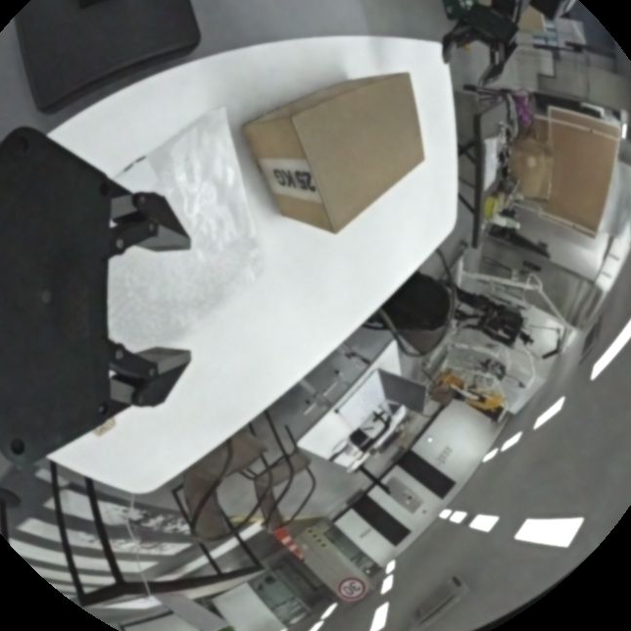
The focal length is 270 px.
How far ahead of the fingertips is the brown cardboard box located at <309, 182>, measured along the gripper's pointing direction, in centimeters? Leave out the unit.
10.8
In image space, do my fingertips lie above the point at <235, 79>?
no
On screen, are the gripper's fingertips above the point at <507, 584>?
yes
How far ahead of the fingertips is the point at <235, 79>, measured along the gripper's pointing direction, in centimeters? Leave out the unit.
8.3
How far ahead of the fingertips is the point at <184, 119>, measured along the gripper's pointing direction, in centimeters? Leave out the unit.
7.1
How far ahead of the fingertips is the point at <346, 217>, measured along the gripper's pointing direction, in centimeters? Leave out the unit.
14.9
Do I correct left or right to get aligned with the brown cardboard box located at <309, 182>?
right
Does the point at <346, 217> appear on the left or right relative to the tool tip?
right
